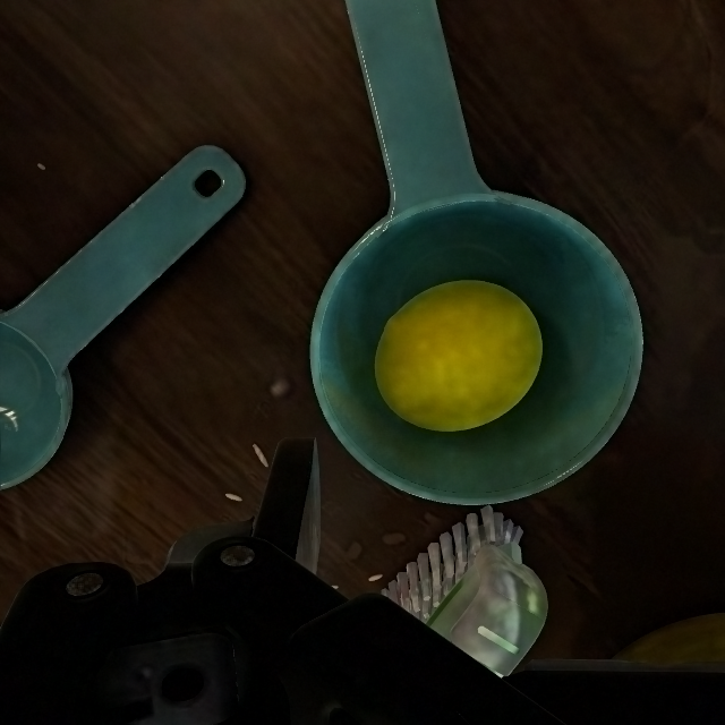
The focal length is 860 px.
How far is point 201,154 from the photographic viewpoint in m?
0.271

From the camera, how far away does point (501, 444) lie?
0.278m

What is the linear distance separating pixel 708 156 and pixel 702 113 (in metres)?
0.014

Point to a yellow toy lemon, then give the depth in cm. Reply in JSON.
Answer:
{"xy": [474, 367], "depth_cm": 24.8}

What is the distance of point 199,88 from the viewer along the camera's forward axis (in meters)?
0.272

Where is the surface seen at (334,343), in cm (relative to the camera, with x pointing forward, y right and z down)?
(26.7, -0.9, -0.6)

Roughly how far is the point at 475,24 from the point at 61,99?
5.20 inches

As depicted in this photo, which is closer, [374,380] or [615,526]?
[374,380]

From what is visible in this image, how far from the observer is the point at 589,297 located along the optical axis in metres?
0.266

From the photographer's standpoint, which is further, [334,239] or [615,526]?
[615,526]

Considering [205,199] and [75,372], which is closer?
[205,199]

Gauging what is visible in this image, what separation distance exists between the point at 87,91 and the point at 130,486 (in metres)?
0.141

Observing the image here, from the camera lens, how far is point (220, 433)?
31.2 centimetres

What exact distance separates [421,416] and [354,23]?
0.371 feet

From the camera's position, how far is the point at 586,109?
0.270m

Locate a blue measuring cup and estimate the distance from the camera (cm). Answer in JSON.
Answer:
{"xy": [172, 202], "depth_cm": 27.2}

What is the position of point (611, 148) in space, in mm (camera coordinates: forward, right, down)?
(274, 79, -68)

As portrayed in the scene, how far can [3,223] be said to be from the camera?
288 millimetres

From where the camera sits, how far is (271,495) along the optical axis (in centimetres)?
13.2
